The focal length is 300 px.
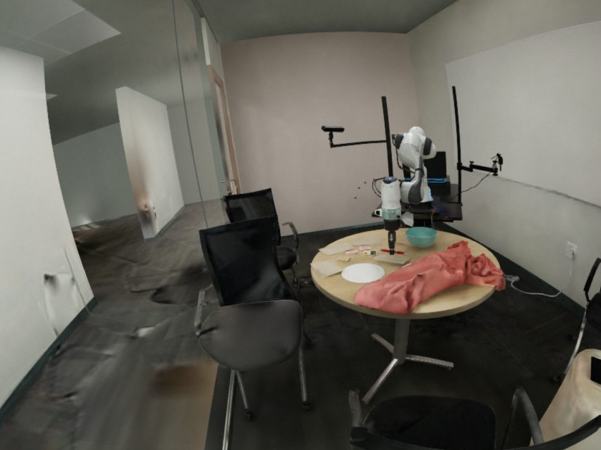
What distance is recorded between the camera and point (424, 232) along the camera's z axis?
154.8cm

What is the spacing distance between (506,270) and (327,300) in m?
1.825

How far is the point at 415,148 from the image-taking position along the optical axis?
1.380 metres

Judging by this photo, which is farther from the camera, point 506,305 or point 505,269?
point 505,269

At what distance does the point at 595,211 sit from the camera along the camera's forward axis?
1372 mm

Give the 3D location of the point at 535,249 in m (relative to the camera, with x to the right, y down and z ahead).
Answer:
(2.071, 0.179, 2.057)

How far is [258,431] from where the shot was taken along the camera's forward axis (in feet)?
4.053

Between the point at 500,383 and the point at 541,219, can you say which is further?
the point at 541,219

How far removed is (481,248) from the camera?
1344 millimetres

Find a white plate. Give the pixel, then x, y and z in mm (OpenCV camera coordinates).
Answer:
[358,270], at (255, 198, 1278)

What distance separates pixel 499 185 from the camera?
246.9 centimetres

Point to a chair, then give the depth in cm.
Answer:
(447, 434), 68.4 cm

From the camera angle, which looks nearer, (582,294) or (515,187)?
(582,294)

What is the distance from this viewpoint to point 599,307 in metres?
0.980

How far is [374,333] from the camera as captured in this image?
73.52 inches

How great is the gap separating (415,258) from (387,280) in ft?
1.091

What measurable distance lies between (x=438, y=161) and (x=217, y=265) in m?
1.761

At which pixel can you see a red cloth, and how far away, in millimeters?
[414, 280], 1006 millimeters

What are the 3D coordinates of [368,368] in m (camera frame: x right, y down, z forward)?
(0.418, 0.849, 1.606)

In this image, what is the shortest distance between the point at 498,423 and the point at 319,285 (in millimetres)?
1182

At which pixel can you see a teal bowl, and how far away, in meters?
[412, 233], 1.561 meters
